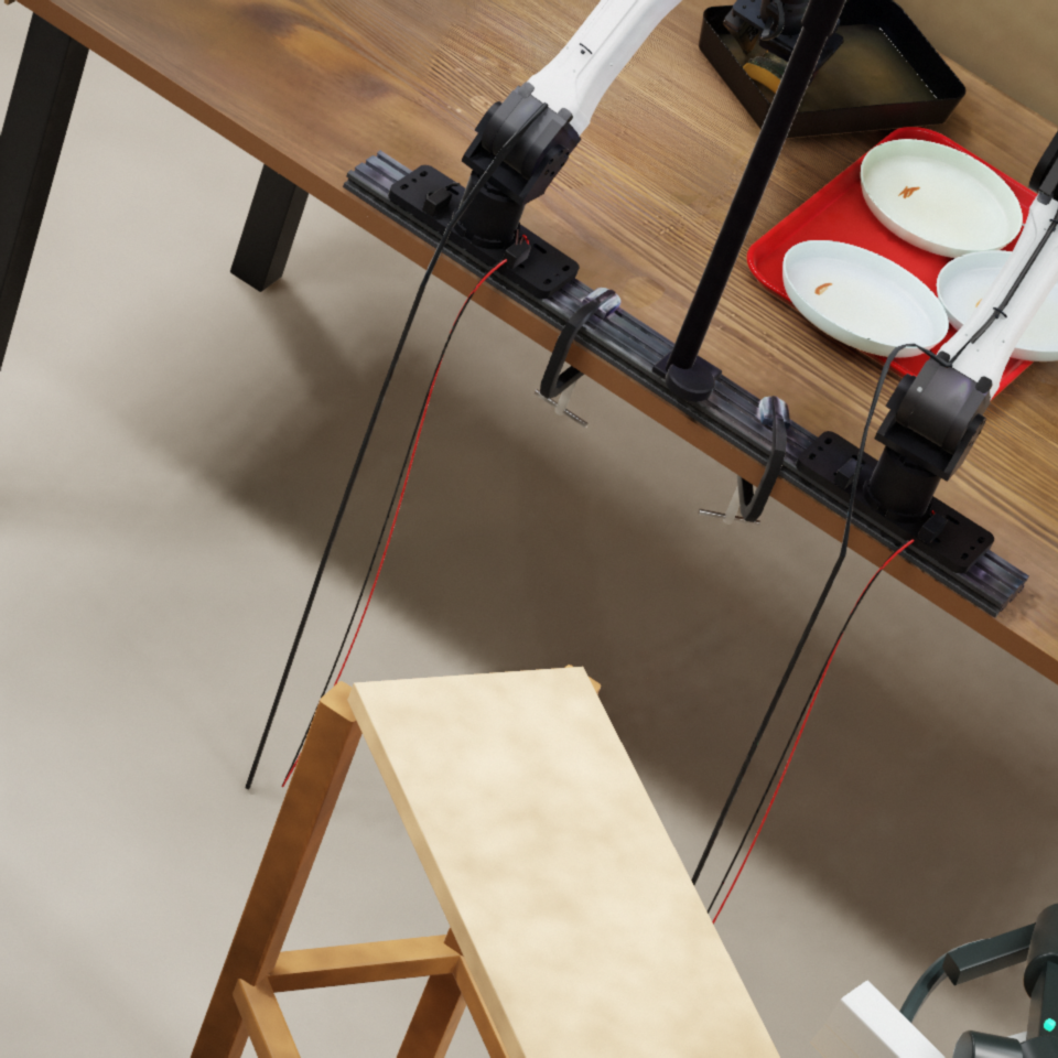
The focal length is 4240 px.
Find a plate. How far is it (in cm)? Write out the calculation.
Location: (862, 278)
Edge pixels: (783, 260), (942, 339)
Size in the image = √((942 − 783)² + (339 − 260)²) = 178 px
Physical size ≈ 18.2 cm
Depth = focal length × physical size / size in the image = 4240 × 18.2 / 178 = 433.5 cm
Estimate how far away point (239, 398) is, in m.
5.134
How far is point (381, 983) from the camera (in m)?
4.505
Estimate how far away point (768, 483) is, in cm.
414.1
